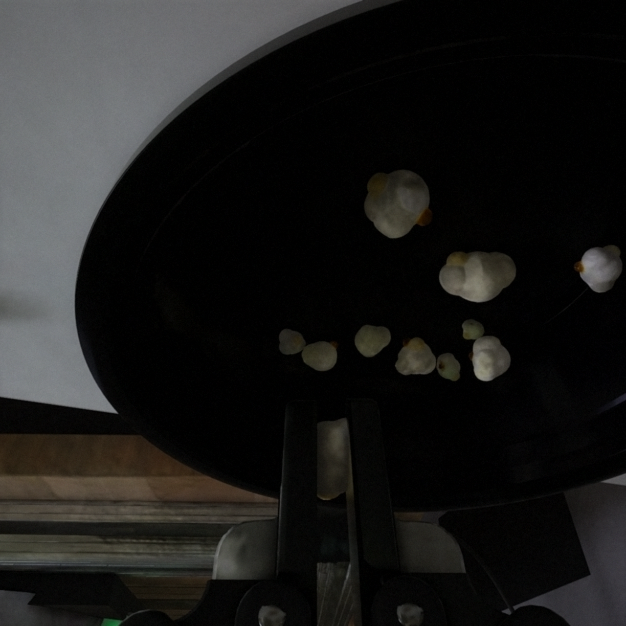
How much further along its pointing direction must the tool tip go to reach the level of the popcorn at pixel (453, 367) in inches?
2.3

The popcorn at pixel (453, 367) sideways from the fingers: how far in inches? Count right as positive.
+2.0

